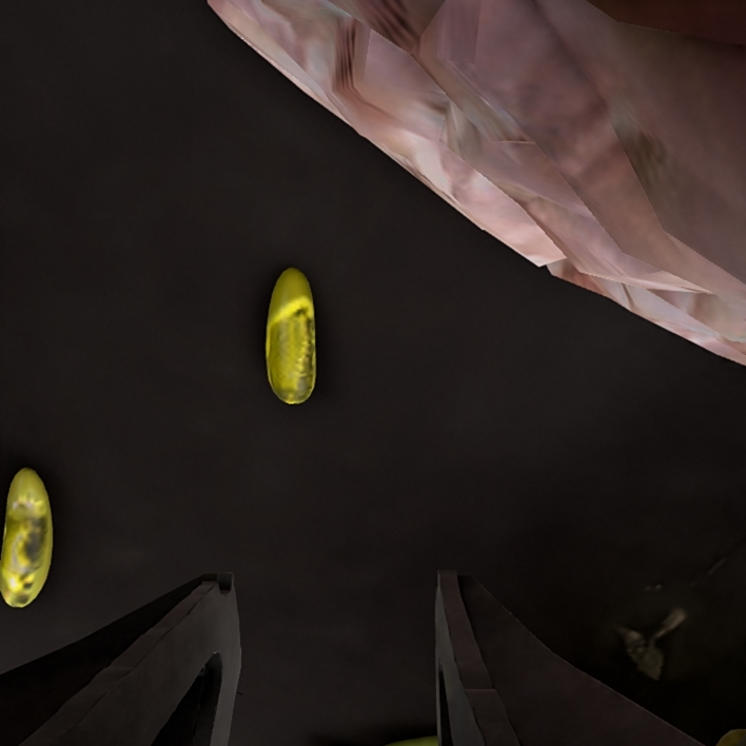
Q1. In the left-right direction, how far is pixel [582, 440] from the fingers?
(A) right 5.6 cm
(B) left 5.6 cm
A1. (A)

Q2. Along the gripper's pointing direction, would pixel [582, 440] lie beyond a 5.9 cm advance?
(A) No
(B) Yes
A2. (B)

Q3. Is 22 cm more than the distance from the fingertips to pixel [20, 266]?
(A) No
(B) Yes
A3. (B)

Q4. Give the straight-line distance between pixel [74, 530] and the tool tip.
(A) 7.0 cm
(B) 12.3 cm
A4. (B)

